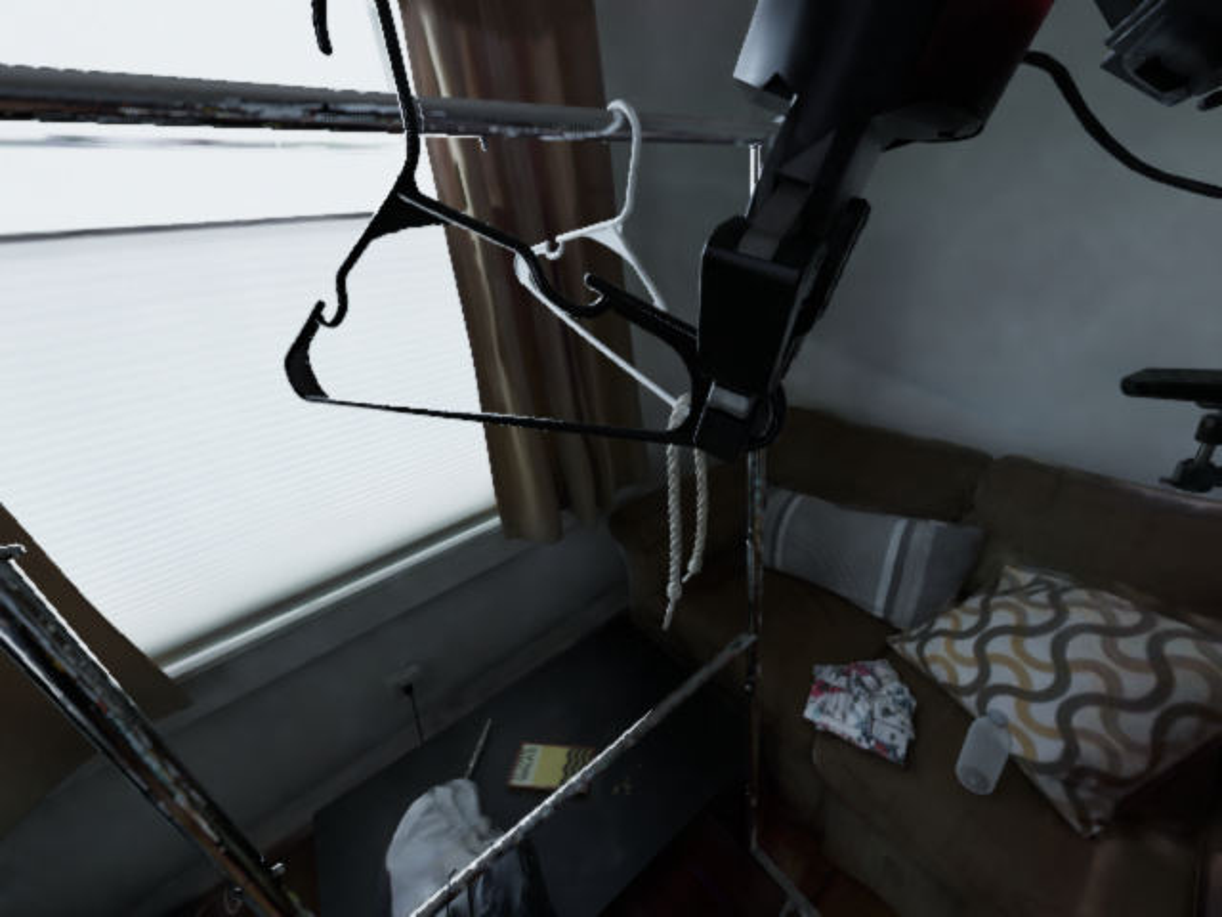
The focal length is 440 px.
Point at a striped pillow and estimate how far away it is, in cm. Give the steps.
Location: (869, 549)
Opposite edges: (856, 603), (874, 510)
Span in pixels = √((874 − 856)² + (603 − 510)²) = 95 px
Real span ≈ 29.1 cm
Depth = focal length × real span / span in pixels = 440 × 29.1 / 95 = 134.8 cm
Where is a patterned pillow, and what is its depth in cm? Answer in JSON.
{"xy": [1135, 725], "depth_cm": 81.5}
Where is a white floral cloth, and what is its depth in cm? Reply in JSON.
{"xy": [846, 694], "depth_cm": 105.1}
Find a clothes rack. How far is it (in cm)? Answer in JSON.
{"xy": [69, 682], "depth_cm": 27.2}
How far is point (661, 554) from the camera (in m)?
1.484
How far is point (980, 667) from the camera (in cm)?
98.2
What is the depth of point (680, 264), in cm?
176.7
